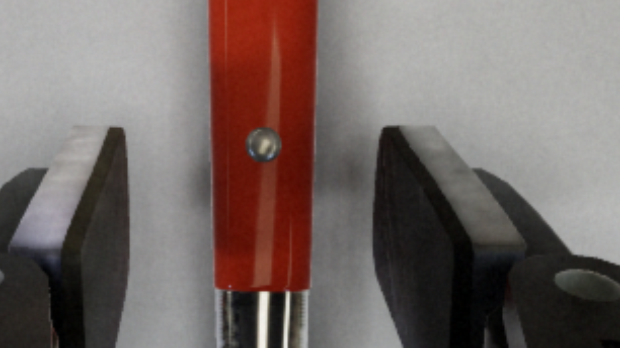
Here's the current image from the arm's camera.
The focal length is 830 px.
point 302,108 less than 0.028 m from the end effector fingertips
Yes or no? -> yes
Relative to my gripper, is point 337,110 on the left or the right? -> right
